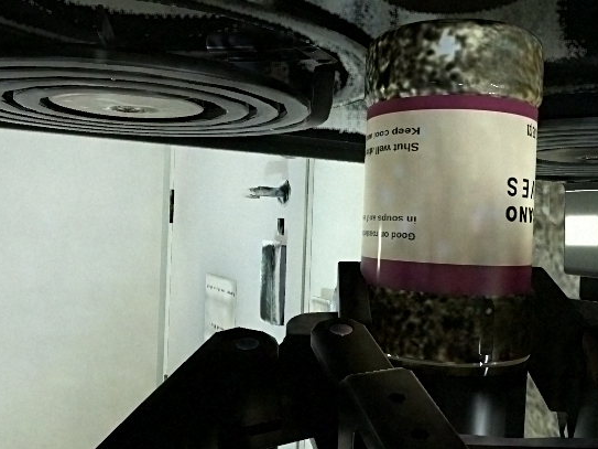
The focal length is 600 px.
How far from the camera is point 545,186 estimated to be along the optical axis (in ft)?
2.193

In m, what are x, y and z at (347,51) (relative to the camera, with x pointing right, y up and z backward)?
(0.015, 0.052, -0.181)

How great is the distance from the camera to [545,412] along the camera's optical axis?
25.88 inches

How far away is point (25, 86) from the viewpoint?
187 millimetres

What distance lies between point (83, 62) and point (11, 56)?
0.017m

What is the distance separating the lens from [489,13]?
15.3 centimetres

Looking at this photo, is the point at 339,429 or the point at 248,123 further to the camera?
the point at 248,123

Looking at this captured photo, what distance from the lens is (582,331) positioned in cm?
12.8

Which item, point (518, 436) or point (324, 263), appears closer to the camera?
point (518, 436)

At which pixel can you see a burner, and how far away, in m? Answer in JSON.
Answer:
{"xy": [50, 87], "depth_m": 0.190}

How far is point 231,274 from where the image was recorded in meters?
1.556

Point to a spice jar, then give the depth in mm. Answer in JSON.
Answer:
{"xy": [435, 227], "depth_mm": 136}

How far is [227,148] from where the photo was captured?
38.0cm

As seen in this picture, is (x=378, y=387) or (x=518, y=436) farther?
(x=518, y=436)

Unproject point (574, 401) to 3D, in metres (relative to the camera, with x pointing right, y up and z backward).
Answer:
(0.058, -0.037, -0.125)

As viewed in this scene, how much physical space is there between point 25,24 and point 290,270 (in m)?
1.028

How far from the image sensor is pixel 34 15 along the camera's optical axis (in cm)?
24.7

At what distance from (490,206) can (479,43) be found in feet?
0.121

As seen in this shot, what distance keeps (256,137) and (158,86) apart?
0.200 metres
